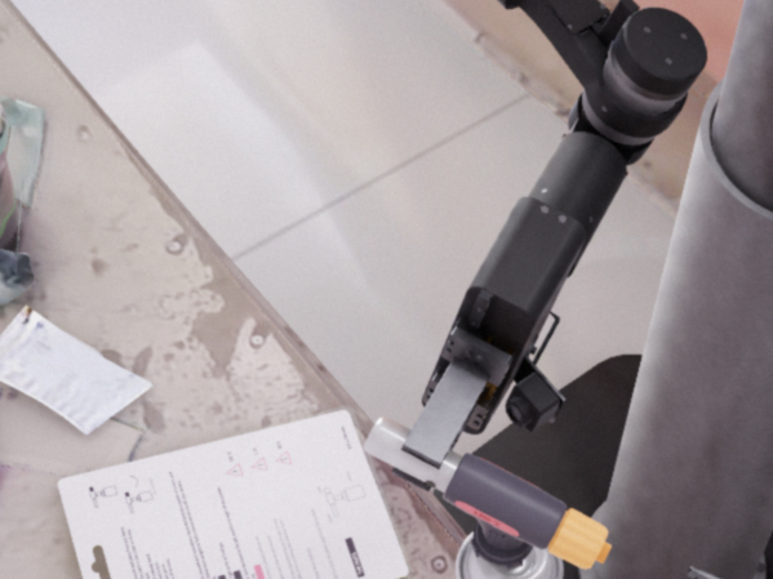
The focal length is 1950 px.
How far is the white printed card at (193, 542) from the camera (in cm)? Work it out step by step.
Actual size ≈ 20.7 cm
Opposite edges: (81, 573), (383, 492)
Size in pixels = √((383 - 81)² + (573 - 492)²) = 313 px
Depth = focal length · actual size / size in pixels = 1950 · 20.7 / 313 = 129.0 cm
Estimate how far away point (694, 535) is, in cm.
193.9
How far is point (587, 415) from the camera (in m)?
2.302
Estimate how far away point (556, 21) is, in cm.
123.0
